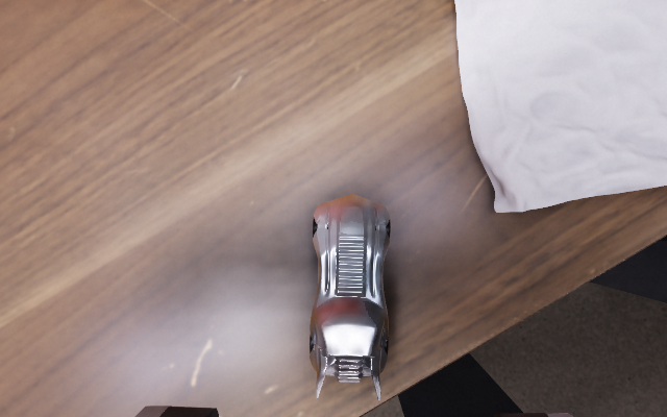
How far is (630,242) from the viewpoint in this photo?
0.158 metres

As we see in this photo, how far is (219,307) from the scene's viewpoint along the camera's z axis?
0.162 m

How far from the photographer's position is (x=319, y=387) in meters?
0.141

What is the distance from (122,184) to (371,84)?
11.3 cm

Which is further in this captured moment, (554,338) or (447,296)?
(554,338)

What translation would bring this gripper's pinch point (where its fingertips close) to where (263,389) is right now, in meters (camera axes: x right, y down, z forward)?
(-0.034, 0.025, 0.076)

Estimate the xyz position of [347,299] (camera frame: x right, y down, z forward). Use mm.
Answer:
(5, 34, 145)

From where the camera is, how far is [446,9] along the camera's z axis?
0.529ft

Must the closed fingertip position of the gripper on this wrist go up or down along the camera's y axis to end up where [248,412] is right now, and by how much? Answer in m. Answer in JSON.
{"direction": "down", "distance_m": 0.034}

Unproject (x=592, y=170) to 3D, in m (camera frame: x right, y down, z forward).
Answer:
(0.101, -0.015, 0.151)

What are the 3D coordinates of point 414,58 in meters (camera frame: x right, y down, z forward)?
(0.034, -0.062, 0.161)

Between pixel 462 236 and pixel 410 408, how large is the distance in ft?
1.758

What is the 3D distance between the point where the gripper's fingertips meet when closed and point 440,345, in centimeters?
8.5

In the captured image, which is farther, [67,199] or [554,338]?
[554,338]

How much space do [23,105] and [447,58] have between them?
0.180 metres

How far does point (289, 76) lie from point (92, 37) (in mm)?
86

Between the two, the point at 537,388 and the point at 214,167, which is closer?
the point at 214,167

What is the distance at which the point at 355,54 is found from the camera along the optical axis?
162 mm

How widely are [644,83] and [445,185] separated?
88mm

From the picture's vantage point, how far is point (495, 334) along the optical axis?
6.26 inches

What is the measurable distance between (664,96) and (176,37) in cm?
20.2

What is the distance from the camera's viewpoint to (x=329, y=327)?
0.141 m

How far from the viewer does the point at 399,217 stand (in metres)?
0.160

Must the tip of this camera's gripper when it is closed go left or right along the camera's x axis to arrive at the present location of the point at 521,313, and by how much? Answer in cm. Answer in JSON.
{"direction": "right", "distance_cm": 7.2}

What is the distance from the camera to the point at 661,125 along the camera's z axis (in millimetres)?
154
